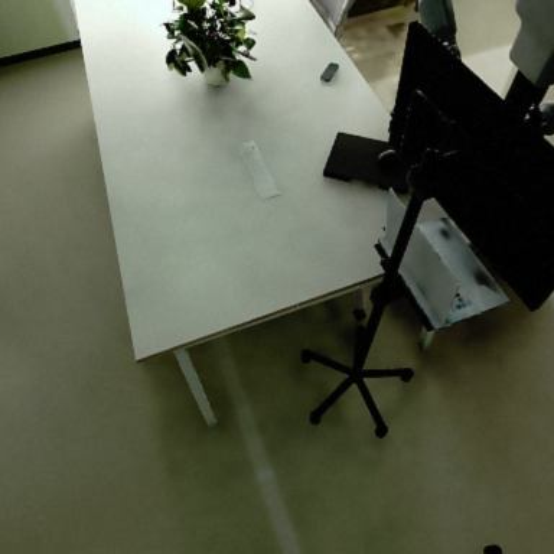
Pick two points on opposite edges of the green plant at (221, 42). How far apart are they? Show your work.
Physical span ≈ 36.1 cm
Edge pixels: (173, 42), (255, 42)
Span in pixels = 255 − 173 = 82 px
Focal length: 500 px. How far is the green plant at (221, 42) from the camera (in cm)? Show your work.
Distance from the camera = focal length × physical span ÷ span in pixels = 500 × 36.1 ÷ 82 = 220.1 cm
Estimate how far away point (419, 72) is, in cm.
117.6
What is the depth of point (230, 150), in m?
2.008
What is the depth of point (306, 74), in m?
2.234
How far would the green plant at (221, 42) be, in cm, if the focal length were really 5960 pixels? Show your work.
Distance from the camera = focal length × physical span ÷ span in pixels = 5960 × 36.1 ÷ 82 = 2623.9 cm
